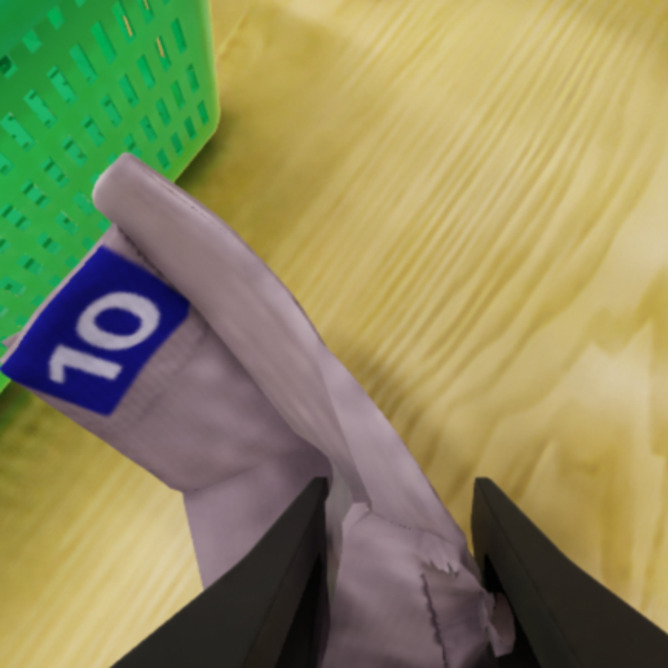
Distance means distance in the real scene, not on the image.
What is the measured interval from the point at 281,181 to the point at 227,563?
0.139 m

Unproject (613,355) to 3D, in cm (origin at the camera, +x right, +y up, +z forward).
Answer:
(9.2, -0.7, 16.0)

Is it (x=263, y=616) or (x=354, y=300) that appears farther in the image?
(x=354, y=300)

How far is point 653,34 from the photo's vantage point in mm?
202

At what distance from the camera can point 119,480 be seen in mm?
168

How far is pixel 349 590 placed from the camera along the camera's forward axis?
0.280 ft

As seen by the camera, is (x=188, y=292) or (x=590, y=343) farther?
(x=590, y=343)

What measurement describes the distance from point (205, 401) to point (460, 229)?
0.120m

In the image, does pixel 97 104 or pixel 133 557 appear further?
pixel 133 557

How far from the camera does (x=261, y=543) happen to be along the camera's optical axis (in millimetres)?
79

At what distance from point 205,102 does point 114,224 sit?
12.1cm

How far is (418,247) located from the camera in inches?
7.16

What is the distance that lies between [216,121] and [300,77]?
0.144 feet

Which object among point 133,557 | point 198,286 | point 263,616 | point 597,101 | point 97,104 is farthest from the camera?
point 597,101

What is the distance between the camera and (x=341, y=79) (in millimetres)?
212

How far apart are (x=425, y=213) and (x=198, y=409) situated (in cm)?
12.0

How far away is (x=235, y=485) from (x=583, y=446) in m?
0.107

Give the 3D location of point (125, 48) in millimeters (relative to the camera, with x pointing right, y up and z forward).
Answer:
(-53, 73, 136)

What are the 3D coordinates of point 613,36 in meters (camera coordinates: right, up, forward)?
(0.117, 0.125, 0.204)

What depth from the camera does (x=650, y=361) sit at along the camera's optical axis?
0.518ft

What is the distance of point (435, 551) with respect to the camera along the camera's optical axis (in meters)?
0.078

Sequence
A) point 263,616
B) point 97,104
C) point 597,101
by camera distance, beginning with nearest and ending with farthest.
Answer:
point 263,616 < point 97,104 < point 597,101

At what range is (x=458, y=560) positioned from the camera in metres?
0.076
